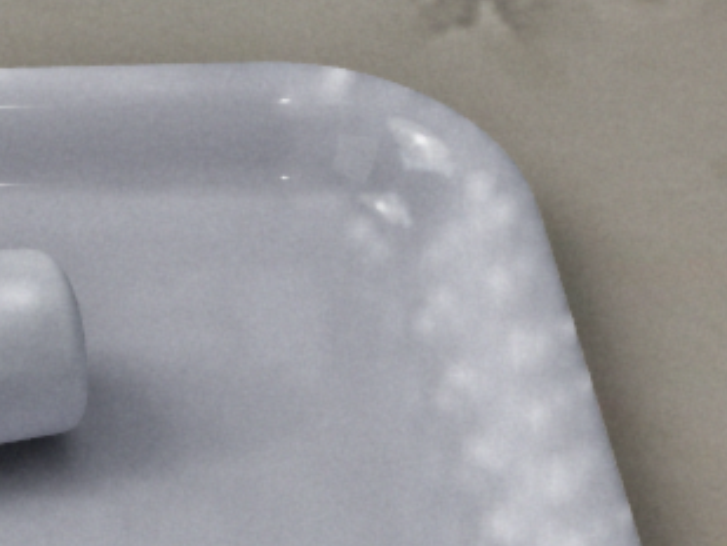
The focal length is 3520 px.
Q1. How far does the point at (111, 340) lie from the point of view of this shot? Report lengths in centimeters. A rough figure will do.
A1. About 38 centimeters

Q2. Work out how far the point at (107, 297) is from the camera's viewpoint. Report lengths in centimeters. A rough figure will do.
A2. About 38 centimeters

Q3. Straight-line distance, the point at (695, 509) to the point at (111, 340)? Report lengths in centimeters. A rough figure will do.
A3. About 6 centimeters

Q4. What depth does the camera see the point at (344, 333) at? Report lengths in centimeters. A rough figure will do.
A4. About 38 centimeters

Q5. The point at (107, 297) to the point at (208, 212), how far? Report lengths in centimeters. A rough figure will do.
A5. About 2 centimeters

Q6. distance camera the point at (208, 212)
Report lengths in centimeters. A rough figure will do.
A6. About 40 centimeters

Q7. Find the distance between the point at (208, 81) and the camera. Report lengths in centimeters. A rough figure will do.
A7. About 40 centimeters

Q8. Depth reading at the point at (132, 215)? Report lengths in centimeters. A rough figure will do.
A8. About 39 centimeters

